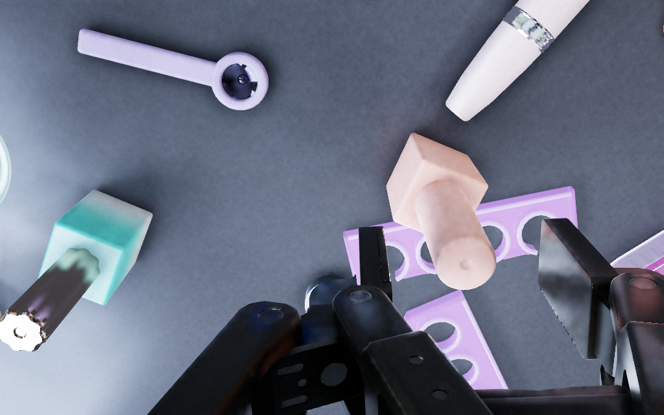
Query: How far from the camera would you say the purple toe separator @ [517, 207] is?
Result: Estimated at 9.6 in.
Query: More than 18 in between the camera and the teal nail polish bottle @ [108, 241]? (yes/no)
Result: no
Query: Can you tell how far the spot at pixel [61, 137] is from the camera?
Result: Maybe 9.6 in.
